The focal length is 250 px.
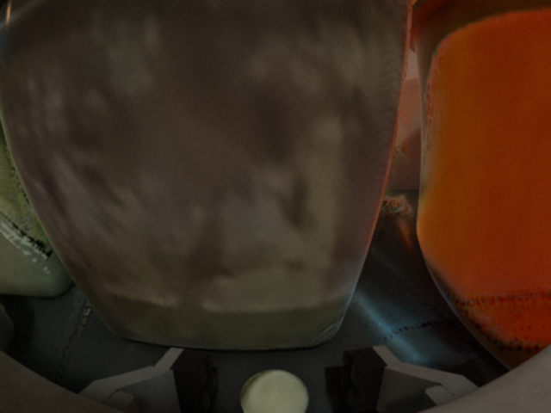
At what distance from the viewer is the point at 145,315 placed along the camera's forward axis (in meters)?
0.083

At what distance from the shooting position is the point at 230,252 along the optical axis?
0.069 m

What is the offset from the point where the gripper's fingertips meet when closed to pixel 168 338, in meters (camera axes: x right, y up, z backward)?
(-0.047, 0.001, -0.014)

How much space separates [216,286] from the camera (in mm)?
75

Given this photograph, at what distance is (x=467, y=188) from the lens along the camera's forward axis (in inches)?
3.36

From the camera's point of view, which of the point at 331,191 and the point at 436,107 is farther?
the point at 436,107

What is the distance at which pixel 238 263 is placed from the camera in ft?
0.232

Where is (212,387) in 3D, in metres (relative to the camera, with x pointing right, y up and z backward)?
(-0.022, -0.063, -0.069)

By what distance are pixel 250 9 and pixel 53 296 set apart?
0.189m

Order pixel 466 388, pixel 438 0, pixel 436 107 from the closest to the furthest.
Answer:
pixel 466 388
pixel 438 0
pixel 436 107

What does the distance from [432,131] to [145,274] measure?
147mm

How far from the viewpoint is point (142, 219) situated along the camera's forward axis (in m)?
0.061

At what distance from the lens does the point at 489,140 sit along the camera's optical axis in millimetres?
67

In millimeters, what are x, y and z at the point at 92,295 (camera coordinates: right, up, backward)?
(-74, -36, -78)

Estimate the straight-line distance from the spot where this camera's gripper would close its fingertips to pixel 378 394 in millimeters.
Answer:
36

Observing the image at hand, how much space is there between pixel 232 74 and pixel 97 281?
83 mm

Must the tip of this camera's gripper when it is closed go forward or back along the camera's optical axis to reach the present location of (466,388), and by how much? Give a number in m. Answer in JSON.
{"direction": "back", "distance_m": 0.040}

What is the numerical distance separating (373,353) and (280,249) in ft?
0.157

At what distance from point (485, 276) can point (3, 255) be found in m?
0.253

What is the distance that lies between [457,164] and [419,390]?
9.2cm

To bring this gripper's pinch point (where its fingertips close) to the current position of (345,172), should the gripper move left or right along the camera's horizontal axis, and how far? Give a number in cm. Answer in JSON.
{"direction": "right", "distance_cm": 1.6}

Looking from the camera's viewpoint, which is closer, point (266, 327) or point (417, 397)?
point (417, 397)

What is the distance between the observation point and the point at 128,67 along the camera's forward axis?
4.3cm

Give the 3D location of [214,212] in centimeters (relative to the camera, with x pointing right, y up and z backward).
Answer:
(-1.5, -0.2, -6.2)

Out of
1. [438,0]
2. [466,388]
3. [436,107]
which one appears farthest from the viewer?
[436,107]

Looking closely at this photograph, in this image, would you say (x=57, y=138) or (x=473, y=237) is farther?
(x=473, y=237)

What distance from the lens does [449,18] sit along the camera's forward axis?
0.065 metres
